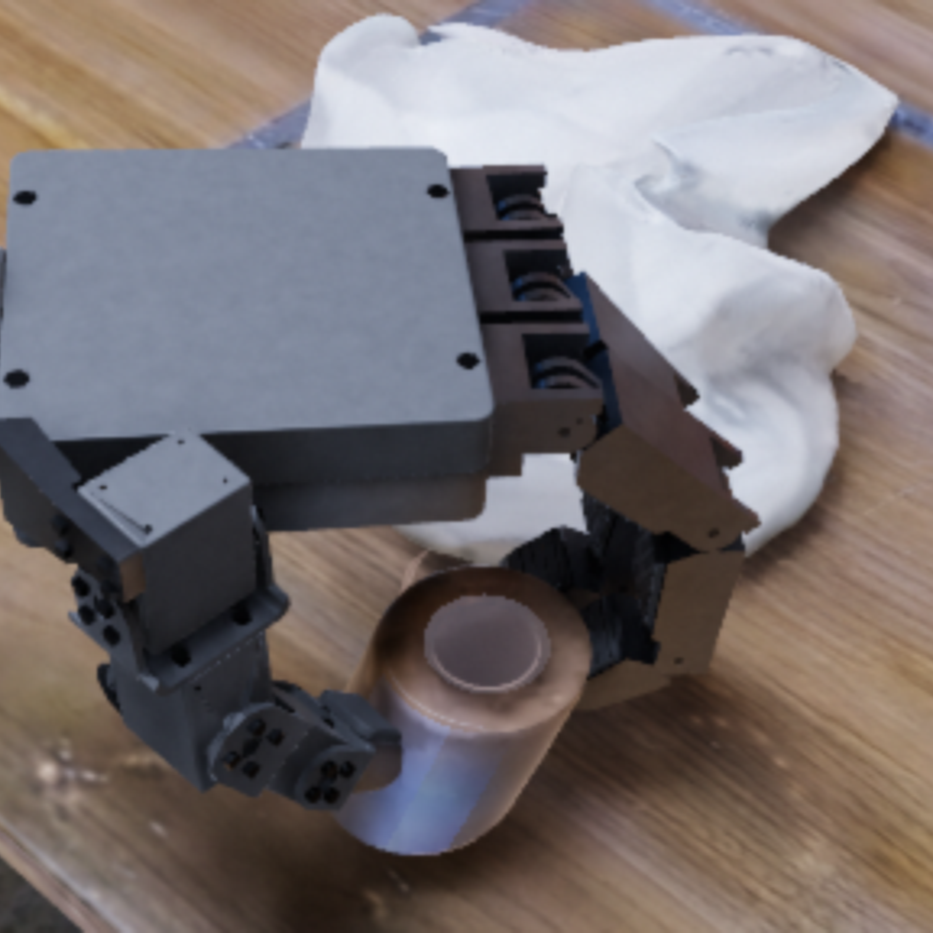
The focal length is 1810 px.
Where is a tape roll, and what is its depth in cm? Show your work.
Position in the image: (429, 659)
Endpoints: (385, 848), (522, 573)
Apparent size = sqrt((522 - 385)^2 + (848 - 573)^2) = 307 px
Real size: about 8.2 cm
Depth = focal length * real size / apparent size = 1810 * 8.2 / 307 = 48.3 cm
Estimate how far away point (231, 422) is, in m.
0.377
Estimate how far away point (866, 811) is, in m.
0.539
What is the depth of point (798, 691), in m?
0.566
